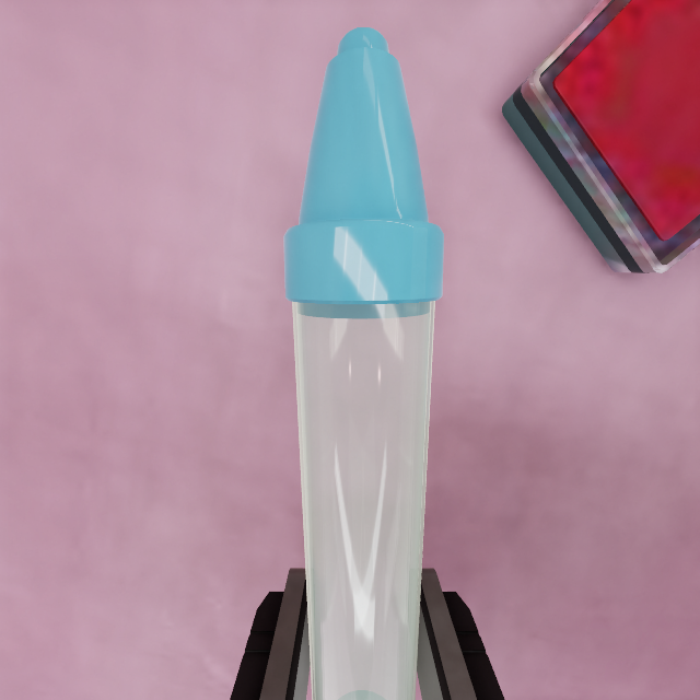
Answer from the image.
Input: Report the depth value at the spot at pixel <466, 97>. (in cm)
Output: 11 cm
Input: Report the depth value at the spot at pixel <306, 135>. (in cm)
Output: 11 cm
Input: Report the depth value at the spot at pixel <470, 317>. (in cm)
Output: 13 cm
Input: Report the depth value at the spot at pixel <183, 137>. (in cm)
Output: 11 cm
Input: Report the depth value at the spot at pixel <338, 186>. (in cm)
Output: 5 cm
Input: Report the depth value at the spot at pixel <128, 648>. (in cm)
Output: 16 cm
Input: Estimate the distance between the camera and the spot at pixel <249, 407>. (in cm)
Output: 13 cm
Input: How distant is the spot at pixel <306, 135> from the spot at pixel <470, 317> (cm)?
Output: 9 cm
